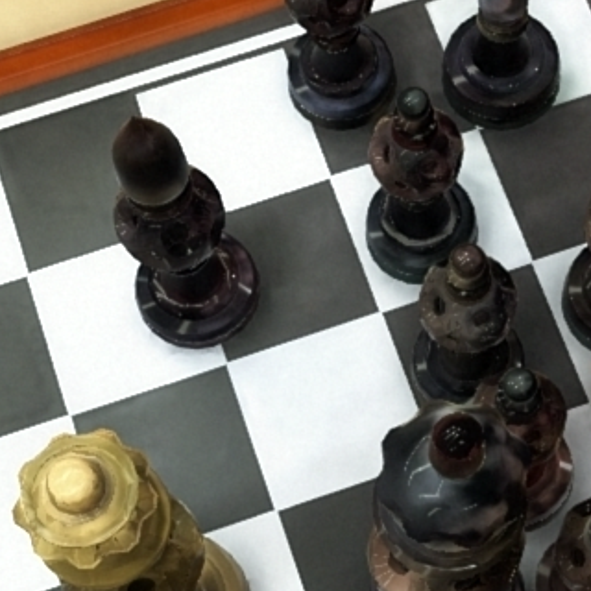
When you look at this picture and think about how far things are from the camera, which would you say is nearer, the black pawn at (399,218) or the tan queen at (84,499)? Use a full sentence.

Of the black pawn at (399,218) and the tan queen at (84,499), the camera is closer to the tan queen.

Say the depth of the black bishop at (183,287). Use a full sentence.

From where the picture was taken, the black bishop at (183,287) is about 0.398 m away.

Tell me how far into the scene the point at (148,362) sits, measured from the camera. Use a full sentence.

The camera sees the point at (148,362) at a depth of 0.410 m.

